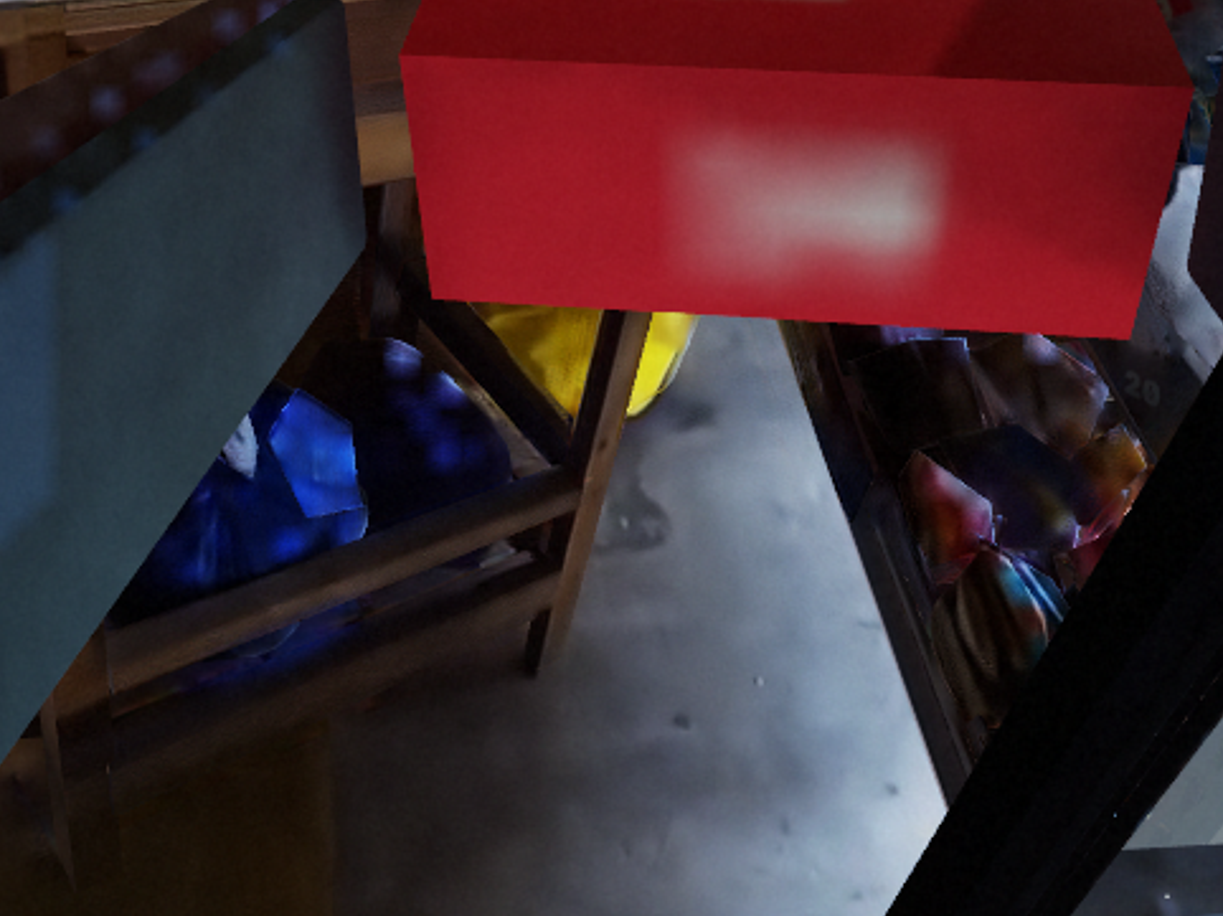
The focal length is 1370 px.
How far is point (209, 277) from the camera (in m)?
0.08
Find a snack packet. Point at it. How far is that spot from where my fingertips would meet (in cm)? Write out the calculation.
Where the fingertips would meet: pixel (781, 112), depth ≈ 10.9 cm
Snack packet: pixel (899, 389), depth ≈ 106.1 cm
Forward = object depth - fingertip depth = 106.1 - 10.9 = 95.2 cm
Right of the fingertips ≈ 11.1 cm
Down from the fingertips ≈ 7.6 cm
Straight-line distance = √(forward² + right² + down²) = √(95.2² + 11.1² + 7.6²) = 96.1 cm
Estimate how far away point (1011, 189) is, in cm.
9.5
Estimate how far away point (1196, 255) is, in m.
0.10
